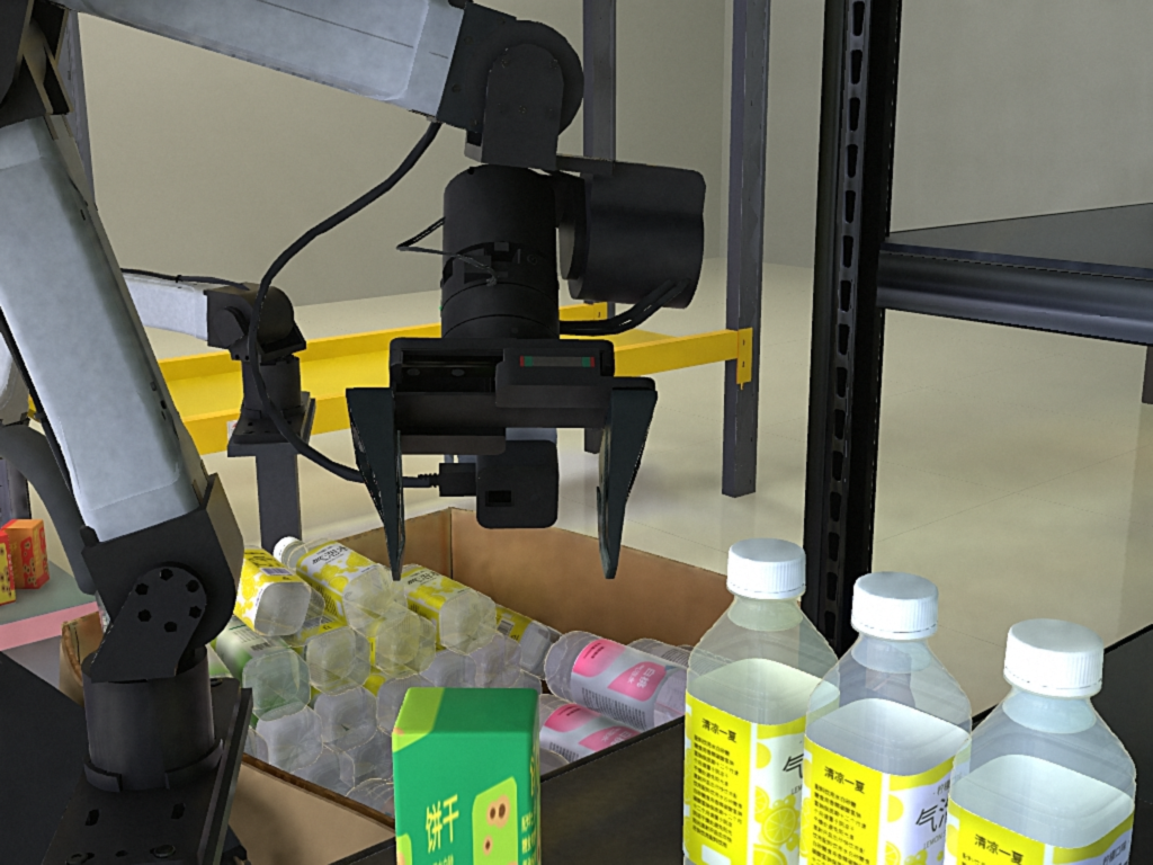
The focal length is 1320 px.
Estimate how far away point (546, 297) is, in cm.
62.5
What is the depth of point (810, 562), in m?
0.807
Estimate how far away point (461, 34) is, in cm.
60.5
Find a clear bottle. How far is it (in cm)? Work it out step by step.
Position in the image: (292, 612)
Opposite edges: (251, 628), (294, 573)
Size in pixels = √((294 - 251)² + (628 - 573)²) = 70 px
Real size ≈ 6.4 cm
Distance = focal length × real size / size in pixels = 1320 × 6.4 / 70 = 120.7 cm
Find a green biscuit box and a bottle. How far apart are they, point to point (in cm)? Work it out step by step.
Green biscuit box: at (492, 816), depth ≈ 51.6 cm
Bottle: at (1079, 802), depth ≈ 43.6 cm
Offset across the image ≈ 20.0 cm
Depth offset = 51.6 - 43.6 = 8.0 cm
Total distance = √(offset across the image² + depth offset²) = √(20.0² + 8.0²) = 21.5 cm
